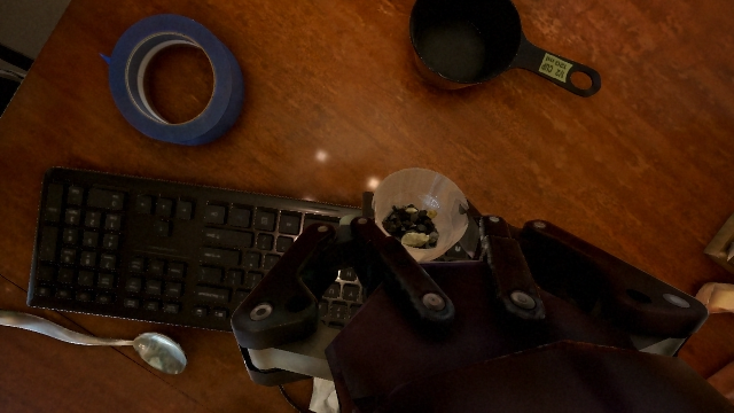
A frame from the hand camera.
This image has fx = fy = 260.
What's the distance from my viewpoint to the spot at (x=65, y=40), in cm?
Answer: ~24.9 cm.
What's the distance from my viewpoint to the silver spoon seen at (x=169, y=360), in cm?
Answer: ~27.2 cm.
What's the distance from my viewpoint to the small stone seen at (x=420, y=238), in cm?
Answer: ~15.8 cm.
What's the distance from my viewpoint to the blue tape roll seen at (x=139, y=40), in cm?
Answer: ~22.7 cm.
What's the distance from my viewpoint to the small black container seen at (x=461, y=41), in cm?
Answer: ~24.9 cm.
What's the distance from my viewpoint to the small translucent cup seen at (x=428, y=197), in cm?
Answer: ~16.9 cm.
